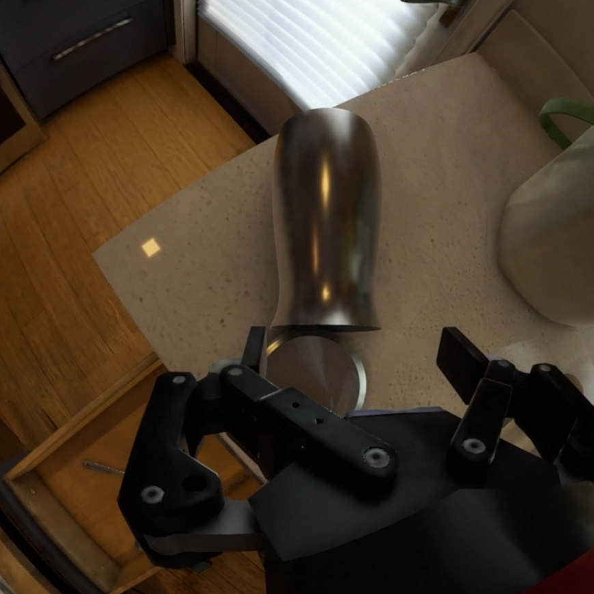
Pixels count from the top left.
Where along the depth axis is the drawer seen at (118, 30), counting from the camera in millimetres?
935

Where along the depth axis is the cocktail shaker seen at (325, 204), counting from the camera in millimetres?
213

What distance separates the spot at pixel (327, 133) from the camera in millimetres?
219

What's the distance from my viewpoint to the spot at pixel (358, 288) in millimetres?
215

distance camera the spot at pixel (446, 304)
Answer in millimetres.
310

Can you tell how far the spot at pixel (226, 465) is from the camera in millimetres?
524

